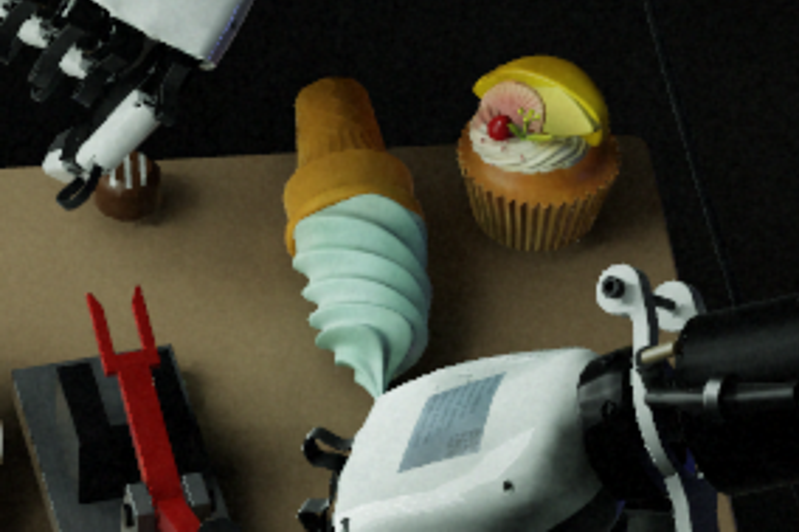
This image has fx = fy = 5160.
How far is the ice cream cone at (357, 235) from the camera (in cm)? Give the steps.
Real span ≈ 5.6 cm
Endpoints: (290, 256), (424, 216)
Span in the image = √((424 − 290)² + (256 − 216)²) = 140 px
Distance = focal length × real span ÷ span in the image = 5160 × 5.6 ÷ 140 = 206.4 cm
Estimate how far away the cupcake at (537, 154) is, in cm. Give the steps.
Real span ≈ 8.1 cm
Endpoints: (509, 62), (567, 247)
Span in the image = √((567 − 509)² + (247 − 62)²) = 194 px
Distance = focal length × real span ÷ span in the image = 5160 × 8.1 ÷ 194 = 215.4 cm
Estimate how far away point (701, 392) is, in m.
1.54
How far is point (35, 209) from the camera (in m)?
2.11
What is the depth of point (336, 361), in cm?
204.1
